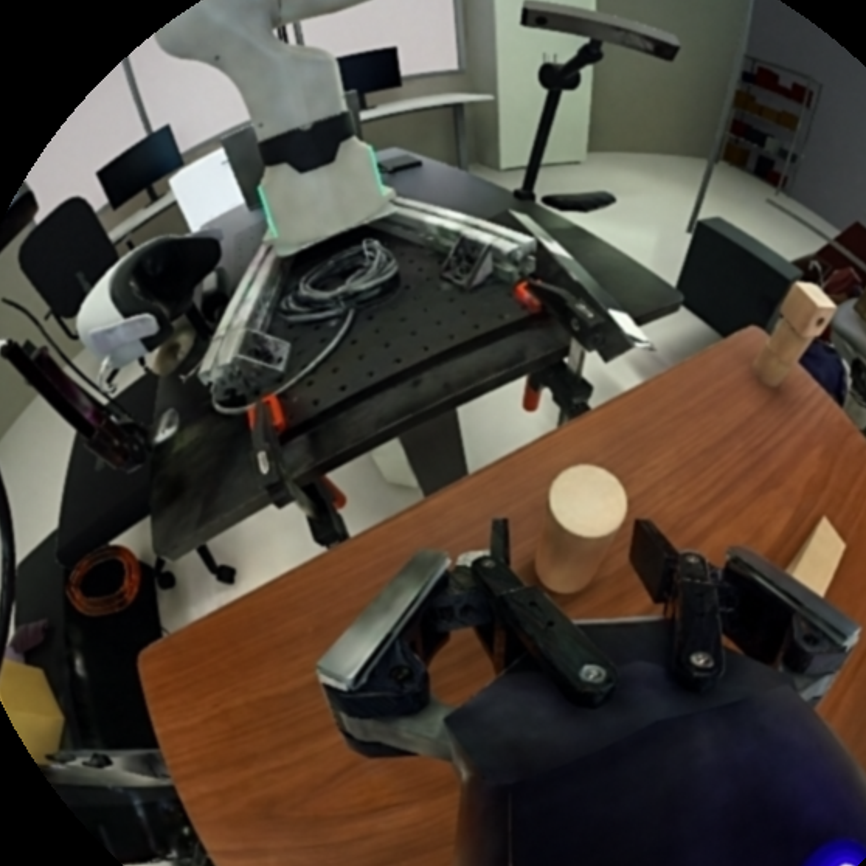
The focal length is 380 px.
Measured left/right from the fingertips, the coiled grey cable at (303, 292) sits nine inches left.
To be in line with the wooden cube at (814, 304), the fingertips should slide seven inches right.
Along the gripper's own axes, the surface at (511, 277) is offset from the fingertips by one inch left, six inches up and nine inches forward.
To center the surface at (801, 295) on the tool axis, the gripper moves seven inches right and six inches up.
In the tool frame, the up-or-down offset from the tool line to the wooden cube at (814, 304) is five inches up.
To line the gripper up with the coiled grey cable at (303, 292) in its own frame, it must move six inches up.
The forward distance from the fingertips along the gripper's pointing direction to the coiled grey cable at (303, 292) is eight inches.
